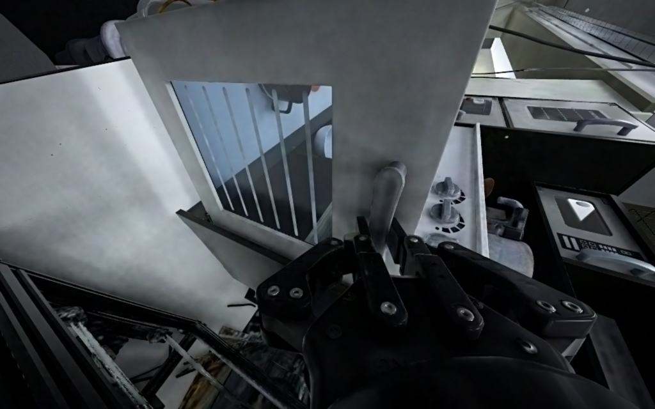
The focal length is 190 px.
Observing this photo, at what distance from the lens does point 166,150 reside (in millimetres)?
342

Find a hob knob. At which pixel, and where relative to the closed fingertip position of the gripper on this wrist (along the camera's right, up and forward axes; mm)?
(439, 215), offset (145, 2, 155)

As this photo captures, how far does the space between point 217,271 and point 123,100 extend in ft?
1.33

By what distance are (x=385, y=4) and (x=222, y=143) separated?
0.694 ft

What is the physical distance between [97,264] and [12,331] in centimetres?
21.5

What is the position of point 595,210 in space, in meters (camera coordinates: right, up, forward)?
(0.703, -0.016, 0.507)

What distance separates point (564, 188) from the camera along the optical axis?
0.56 m

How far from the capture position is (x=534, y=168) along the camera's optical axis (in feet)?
1.84

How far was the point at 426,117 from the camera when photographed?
0.387ft

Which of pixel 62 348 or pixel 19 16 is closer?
pixel 62 348

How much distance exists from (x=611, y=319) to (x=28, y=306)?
942mm

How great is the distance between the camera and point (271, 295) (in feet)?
0.26

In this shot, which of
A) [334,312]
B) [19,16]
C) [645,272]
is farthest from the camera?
[19,16]

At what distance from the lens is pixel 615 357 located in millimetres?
384

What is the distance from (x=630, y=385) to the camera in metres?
0.35

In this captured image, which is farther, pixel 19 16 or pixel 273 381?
pixel 19 16

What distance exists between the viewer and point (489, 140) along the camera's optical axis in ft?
1.86

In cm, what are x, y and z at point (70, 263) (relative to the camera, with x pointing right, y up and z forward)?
(-36.8, -8.4, 27.7)
